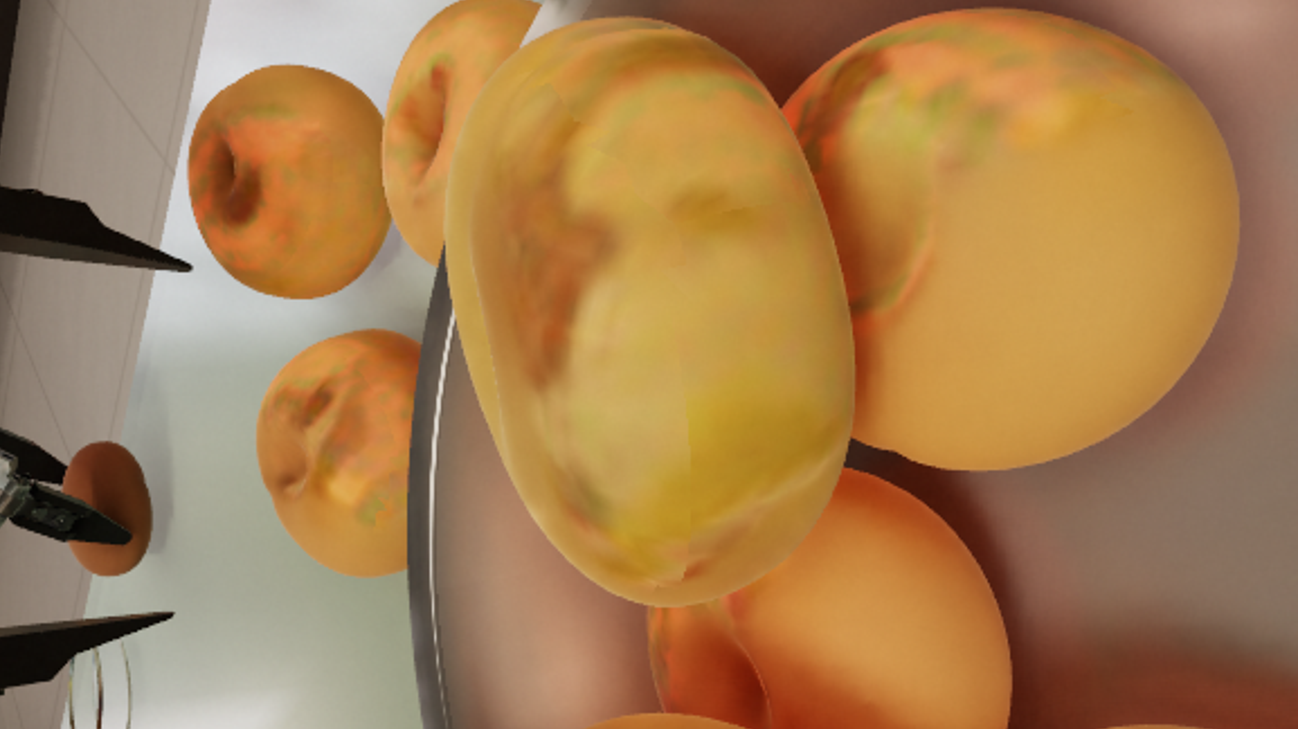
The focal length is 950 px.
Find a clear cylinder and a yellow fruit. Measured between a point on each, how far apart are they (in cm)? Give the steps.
Clear cylinder: pixel (88, 712), depth ≈ 62.6 cm
Yellow fruit: pixel (608, 275), depth ≈ 12.3 cm
Gap across the image ≈ 48.3 cm
Depth gap = 62.6 − 12.3 = 50.3 cm
Distance = √(gap across the image² + depth gap²) = √(48.3² + 50.3²) = 69.7 cm
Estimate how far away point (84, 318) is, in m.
2.05
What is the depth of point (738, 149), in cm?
12.7
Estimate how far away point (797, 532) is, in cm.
14.4
